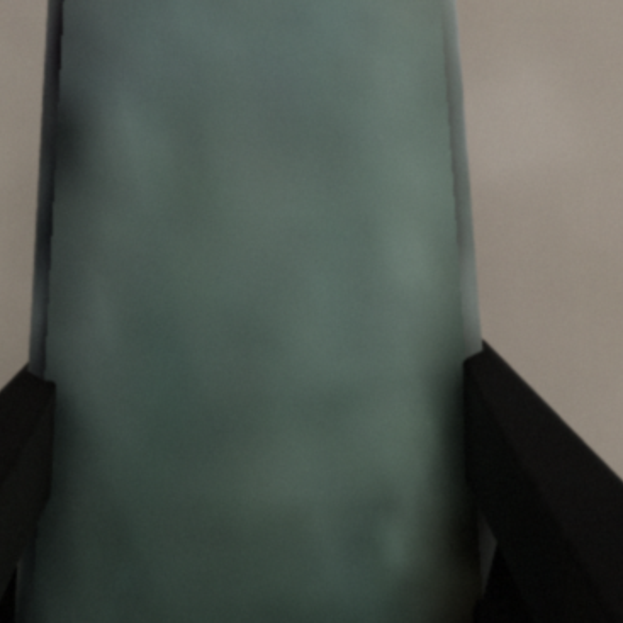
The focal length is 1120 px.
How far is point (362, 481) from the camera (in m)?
0.101
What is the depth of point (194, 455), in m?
0.102
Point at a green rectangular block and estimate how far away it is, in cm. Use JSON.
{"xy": [179, 117], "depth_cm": 10.8}
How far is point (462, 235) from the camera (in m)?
0.105
